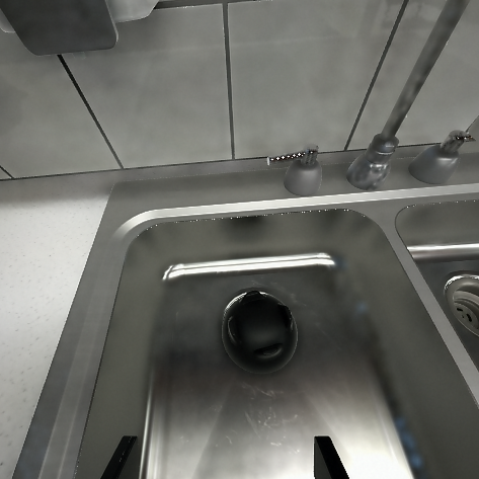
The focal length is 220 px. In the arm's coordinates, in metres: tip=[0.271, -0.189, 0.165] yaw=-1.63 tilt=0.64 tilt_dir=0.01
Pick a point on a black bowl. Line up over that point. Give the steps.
Black bowl: at (249, 322)
Spot straight below the gripper: (238, 405)
Offset right in the image: about 0.019 m
Offset up in the image: about 0.098 m
Image right, in the arm's axes = (cos(yaw), sin(yaw)) = (cos(-1.63), sin(-1.63)) = (-0.059, -0.998)
Image up, in the arm's axes = (-sin(yaw), cos(yaw)) = (0.998, -0.059)
Move = offset right * image right + offset up * image up = 0.019 * (-0.059, -0.998) + 0.098 * (0.998, -0.059) = (0.097, -0.025) m
Goal = tip + move = (0.271, -0.189) + (0.097, -0.025) = (0.368, -0.214) m
Length of the move = sqrt(0.097^2 + (-0.025)^2) = 0.100 m
Already lined up (within 0.02 m)? 0.100 >= 0.02, so no
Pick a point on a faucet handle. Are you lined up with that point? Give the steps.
Faucet handle: at (458, 142)
Spot straight below the gripper: (238, 405)
Offset right in the image: about 0.309 m
Offset up in the image: about 0.297 m
Image right, in the arm's axes = (cos(yaw), sin(yaw)) = (cos(-1.63), sin(-1.63)) = (-0.059, -0.998)
Image up, in the arm's axes = (-sin(yaw), cos(yaw)) = (0.998, -0.059)
Move = offset right * image right + offset up * image up = 0.309 * (-0.059, -0.998) + 0.297 * (0.998, -0.059) = (0.278, -0.326) m
Goal = tip + move = (0.271, -0.189) + (0.278, -0.326) = (0.549, -0.515) m
Length of the move = sqrt(0.278^2 + (-0.326)^2) = 0.428 m
Lined up (within 0.02 m)? 0.428 >= 0.02, so no
